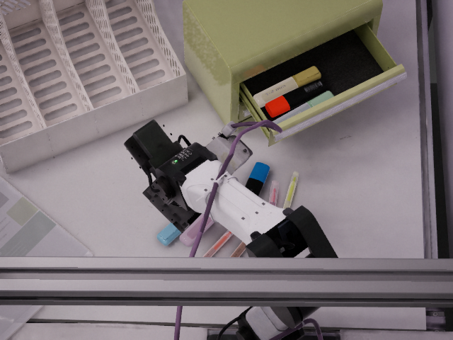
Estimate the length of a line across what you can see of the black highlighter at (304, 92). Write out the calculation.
True size: about 7.2 cm
Edges: (287, 101), (325, 82)
Size in the image = sqrt((325 - 287)^2 + (101 - 82)^2) = 42 px
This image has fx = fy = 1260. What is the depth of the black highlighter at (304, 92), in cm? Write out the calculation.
Depth = focal length * true size / size in the image = 1260 * 7.2 / 42 = 216.0 cm
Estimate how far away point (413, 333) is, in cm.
193.9
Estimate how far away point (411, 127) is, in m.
2.12
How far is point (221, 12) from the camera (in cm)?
199.0
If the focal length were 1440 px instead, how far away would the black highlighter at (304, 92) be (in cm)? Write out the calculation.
Depth = focal length * true size / size in the image = 1440 * 7.2 / 42 = 246.9 cm
